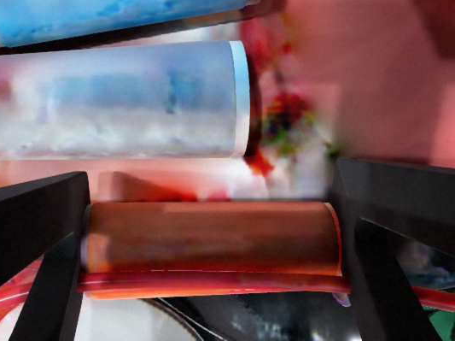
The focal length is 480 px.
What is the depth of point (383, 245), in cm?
8.5
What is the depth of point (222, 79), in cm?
8.4
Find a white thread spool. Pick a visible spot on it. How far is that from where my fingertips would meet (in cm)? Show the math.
Where the fingertips would meet: at (210, 194), depth ≈ 10.0 cm
White thread spool: at (43, 87), depth ≈ 8.5 cm
Ahead = object depth - fingertip depth = 8.5 - 10.0 = -1.5 cm
Right of the fingertips ≈ -3.0 cm
Down from the fingertips ≈ -1.9 cm
Distance = sqrt(ahead^2 + right^2 + down^2) = sqrt((-1.5)^2 + (-3.0)^2 + (-1.9)^2) = 3.9 cm
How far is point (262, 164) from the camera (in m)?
0.111
